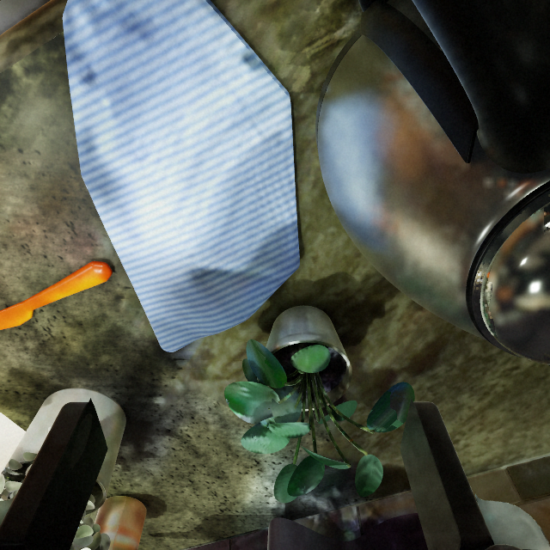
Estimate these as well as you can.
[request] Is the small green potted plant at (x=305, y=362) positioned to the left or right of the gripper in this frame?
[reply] right
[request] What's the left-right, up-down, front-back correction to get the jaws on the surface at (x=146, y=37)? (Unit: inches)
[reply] left: 2.9 inches, up: 3.3 inches, forward: 8.5 inches
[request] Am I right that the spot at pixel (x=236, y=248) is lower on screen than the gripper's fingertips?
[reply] no
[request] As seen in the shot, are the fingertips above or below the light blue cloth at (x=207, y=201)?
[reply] below
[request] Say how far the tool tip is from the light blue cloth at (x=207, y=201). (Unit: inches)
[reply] 8.7 inches
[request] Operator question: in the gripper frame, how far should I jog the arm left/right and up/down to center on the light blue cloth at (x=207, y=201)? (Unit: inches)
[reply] left: 1.7 inches, down: 1.0 inches
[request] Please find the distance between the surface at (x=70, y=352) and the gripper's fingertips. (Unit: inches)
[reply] 14.7 inches
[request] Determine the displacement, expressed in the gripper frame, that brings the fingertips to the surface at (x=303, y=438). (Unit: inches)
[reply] right: 1.6 inches, down: 13.4 inches, forward: 10.0 inches
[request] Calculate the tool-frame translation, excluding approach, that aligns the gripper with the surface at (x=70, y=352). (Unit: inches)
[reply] left: 7.9 inches, down: 7.8 inches
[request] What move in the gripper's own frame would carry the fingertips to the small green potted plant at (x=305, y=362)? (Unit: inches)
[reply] right: 1.2 inches, down: 5.6 inches, forward: 6.6 inches
